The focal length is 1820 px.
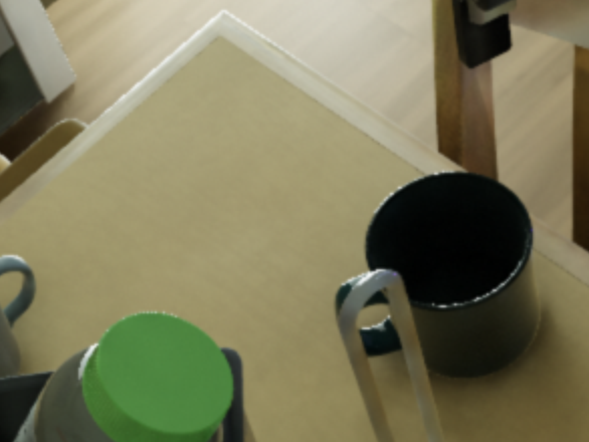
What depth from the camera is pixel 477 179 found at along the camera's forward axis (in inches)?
45.24

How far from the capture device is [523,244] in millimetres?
1139

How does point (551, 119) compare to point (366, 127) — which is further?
point (551, 119)

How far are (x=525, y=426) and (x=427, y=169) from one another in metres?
0.217

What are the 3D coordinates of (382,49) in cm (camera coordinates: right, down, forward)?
(11.6, -22.5, 238.0)

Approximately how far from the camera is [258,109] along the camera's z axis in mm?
1338

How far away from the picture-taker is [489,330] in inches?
44.33

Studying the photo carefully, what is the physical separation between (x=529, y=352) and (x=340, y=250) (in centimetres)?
15.6

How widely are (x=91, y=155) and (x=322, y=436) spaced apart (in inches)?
12.11

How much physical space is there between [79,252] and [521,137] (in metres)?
1.056

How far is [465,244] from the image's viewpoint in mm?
1206

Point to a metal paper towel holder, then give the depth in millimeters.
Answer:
(370,390), 901 millimeters

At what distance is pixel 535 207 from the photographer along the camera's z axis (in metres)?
2.185

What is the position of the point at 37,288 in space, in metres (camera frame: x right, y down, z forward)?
(-0.182, 0.048, 1.284)

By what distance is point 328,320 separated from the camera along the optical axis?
1.218 metres

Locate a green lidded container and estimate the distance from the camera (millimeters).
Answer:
[167, 362], 736 millimeters

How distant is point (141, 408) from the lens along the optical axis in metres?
0.717
